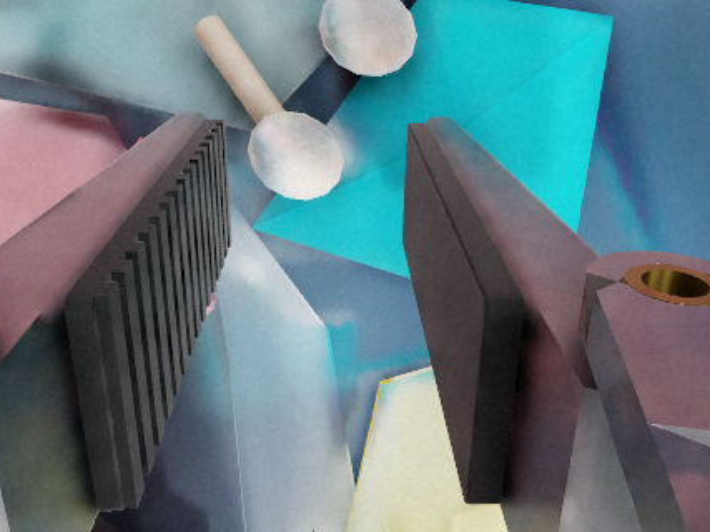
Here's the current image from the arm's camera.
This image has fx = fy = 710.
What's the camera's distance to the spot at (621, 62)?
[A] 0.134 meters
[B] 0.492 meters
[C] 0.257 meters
[A]

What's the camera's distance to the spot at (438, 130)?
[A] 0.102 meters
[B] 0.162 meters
[A]

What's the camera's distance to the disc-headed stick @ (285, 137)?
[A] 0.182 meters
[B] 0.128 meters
[B]

